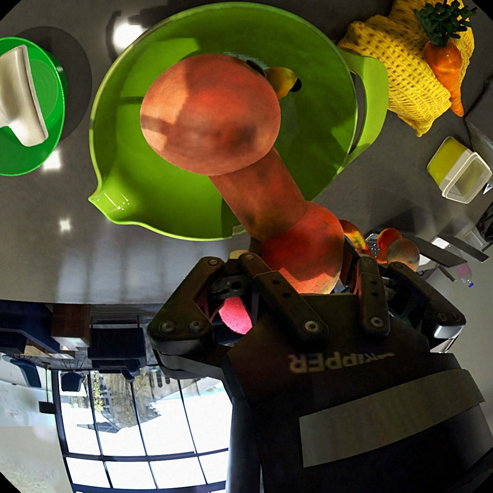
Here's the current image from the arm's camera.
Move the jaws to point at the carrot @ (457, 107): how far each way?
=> 204 mm to the right / 148 mm up
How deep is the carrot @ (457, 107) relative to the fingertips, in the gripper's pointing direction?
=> ~59 mm
